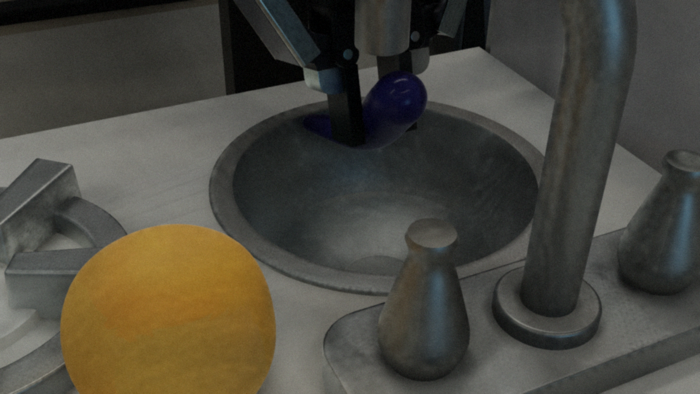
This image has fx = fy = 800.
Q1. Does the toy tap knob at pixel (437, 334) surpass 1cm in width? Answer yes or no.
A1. yes

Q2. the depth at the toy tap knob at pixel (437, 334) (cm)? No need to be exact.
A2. Looks like 24cm.

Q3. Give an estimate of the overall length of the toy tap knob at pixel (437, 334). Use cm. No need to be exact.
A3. I'd say 5cm.

